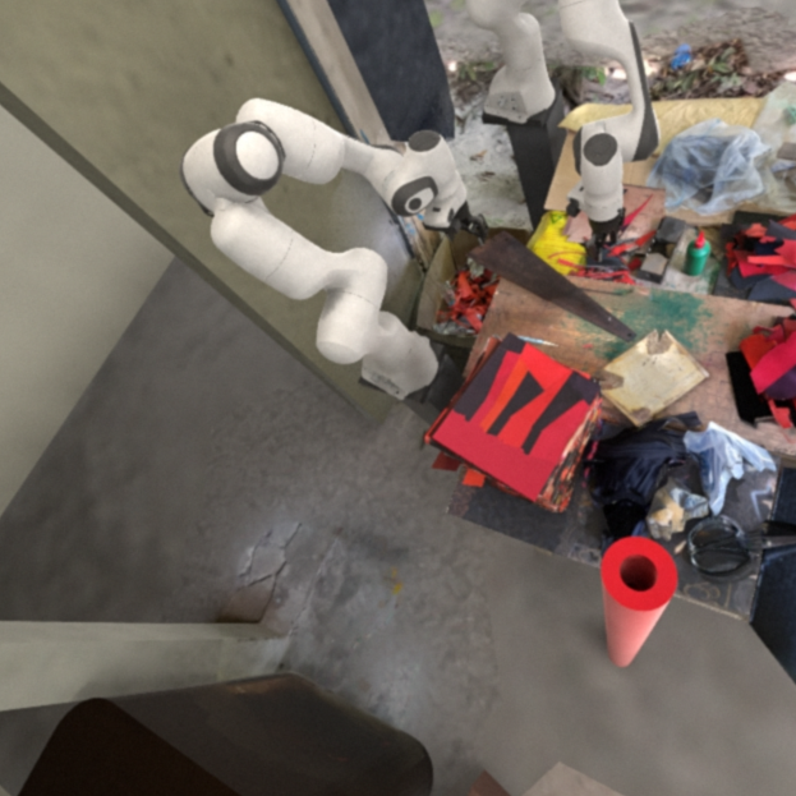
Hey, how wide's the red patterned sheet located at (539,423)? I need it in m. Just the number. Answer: 0.230
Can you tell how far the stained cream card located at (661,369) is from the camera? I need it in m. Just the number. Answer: 1.168
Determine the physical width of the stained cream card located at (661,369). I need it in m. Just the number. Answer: 0.213
